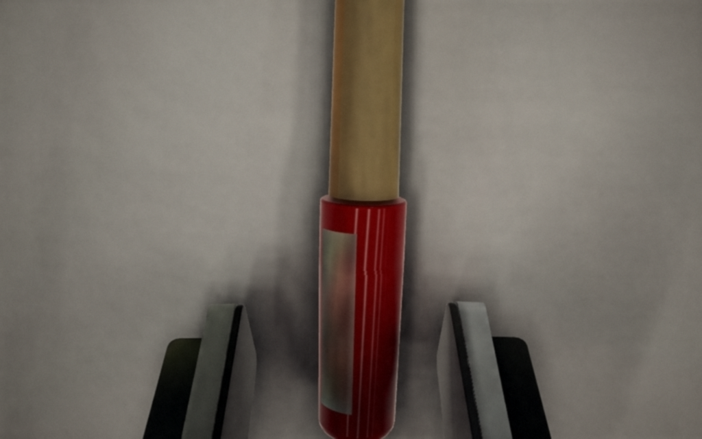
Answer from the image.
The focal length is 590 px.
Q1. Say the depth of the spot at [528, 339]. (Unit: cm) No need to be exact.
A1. Looks like 13 cm.

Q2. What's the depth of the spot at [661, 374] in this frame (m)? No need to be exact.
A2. 0.13 m or so.

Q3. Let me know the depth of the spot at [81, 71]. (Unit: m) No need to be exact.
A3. The spot at [81, 71] sits about 0.12 m away.

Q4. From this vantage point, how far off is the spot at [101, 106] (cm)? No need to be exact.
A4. It's 12 cm away.

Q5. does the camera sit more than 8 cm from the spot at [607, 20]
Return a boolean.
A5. true

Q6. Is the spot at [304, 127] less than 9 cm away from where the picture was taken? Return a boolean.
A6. false

